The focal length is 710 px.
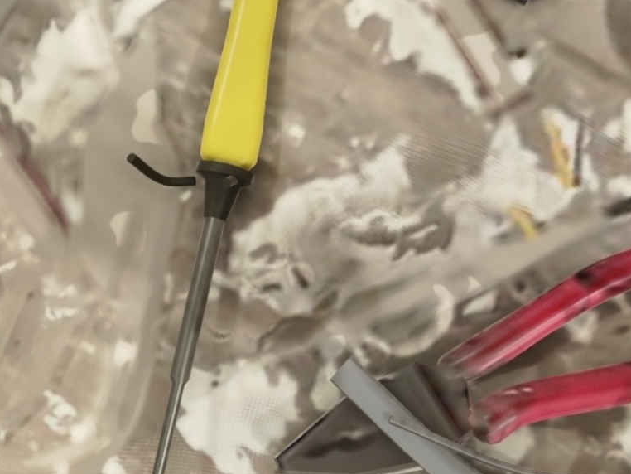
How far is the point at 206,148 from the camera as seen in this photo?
26.8cm

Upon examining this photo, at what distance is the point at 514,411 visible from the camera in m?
0.248

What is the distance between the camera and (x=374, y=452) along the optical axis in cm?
25.9

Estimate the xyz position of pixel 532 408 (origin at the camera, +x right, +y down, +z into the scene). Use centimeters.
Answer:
(7.7, 6.1, 24.7)

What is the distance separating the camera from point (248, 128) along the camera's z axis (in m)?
0.270

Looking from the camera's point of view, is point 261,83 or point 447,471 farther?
point 261,83

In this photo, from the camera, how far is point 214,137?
0.268 metres

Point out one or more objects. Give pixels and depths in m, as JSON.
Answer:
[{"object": "yellow soldering iron", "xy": [232, 162], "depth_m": 0.270}, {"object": "red handled pliers", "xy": [425, 399], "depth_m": 0.261}]

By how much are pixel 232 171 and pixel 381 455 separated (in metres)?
0.118

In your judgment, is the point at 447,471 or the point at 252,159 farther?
the point at 252,159

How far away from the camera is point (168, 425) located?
10.35 inches

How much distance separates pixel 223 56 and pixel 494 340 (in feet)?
0.481

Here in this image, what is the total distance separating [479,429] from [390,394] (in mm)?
34

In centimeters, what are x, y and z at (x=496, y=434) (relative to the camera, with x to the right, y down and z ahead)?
(6.4, 7.0, 24.8)

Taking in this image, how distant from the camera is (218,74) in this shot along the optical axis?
272mm

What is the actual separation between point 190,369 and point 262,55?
0.120 m

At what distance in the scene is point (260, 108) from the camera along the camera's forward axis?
0.272m
